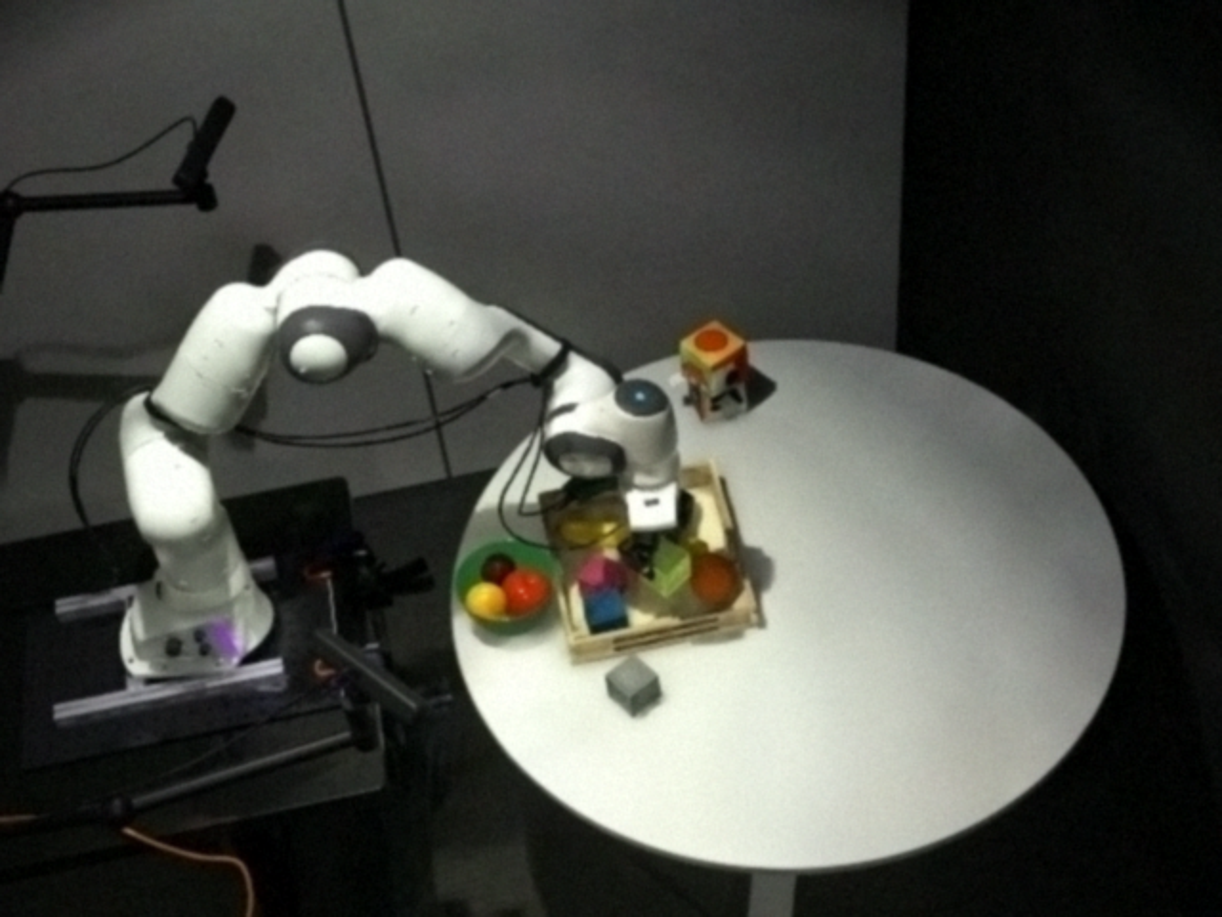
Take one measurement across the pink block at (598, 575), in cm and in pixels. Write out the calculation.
Real size ≈ 7.3 cm
Endpoints: (576, 576), (625, 574)
Apparent size = √((625 - 576)² + (576 - 574)²) = 49 px
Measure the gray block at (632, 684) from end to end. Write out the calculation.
Real size ≈ 7.4 cm
Endpoints: (614, 666), (650, 702)
Apparent size = √((650 - 614)² + (702 - 666)²) = 51 px
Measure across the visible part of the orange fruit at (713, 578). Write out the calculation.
Real size ≈ 7.2 cm
Endpoints: (713, 552), (713, 601)
Apparent size = 601 - 552 = 49 px
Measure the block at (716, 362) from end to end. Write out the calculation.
Real size ≈ 10.5 cm
Endpoints: (697, 330), (731, 387)
Apparent size = √((731 - 697)² + (387 - 330)²) = 66 px
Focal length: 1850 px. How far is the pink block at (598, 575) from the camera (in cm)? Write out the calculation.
Depth = focal length · real size / apparent size = 1850 · 7.3 / 49 = 275.6 cm
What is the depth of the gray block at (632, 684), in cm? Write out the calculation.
Depth = focal length · real size / apparent size = 1850 · 7.4 / 51 = 268.4 cm
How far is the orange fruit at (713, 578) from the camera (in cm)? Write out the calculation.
Depth = focal length · real size / apparent size = 1850 · 7.2 / 49 = 271.8 cm
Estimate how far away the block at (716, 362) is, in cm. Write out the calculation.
Depth = focal length · real size / apparent size = 1850 · 10.5 / 66 = 294.3 cm
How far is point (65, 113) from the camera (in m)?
3.14
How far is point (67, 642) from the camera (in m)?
2.73
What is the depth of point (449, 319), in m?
2.31
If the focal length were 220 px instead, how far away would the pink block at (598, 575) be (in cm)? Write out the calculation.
Depth = focal length · real size / apparent size = 220 · 7.3 / 49 = 32.8 cm
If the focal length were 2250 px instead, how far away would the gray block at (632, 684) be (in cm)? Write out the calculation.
Depth = focal length · real size / apparent size = 2250 · 7.4 / 51 = 326.5 cm
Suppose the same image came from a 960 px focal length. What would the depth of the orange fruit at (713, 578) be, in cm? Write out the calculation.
Depth = focal length · real size / apparent size = 960 · 7.2 / 49 = 141.1 cm
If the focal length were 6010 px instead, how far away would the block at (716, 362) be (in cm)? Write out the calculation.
Depth = focal length · real size / apparent size = 6010 · 10.5 / 66 = 956.1 cm
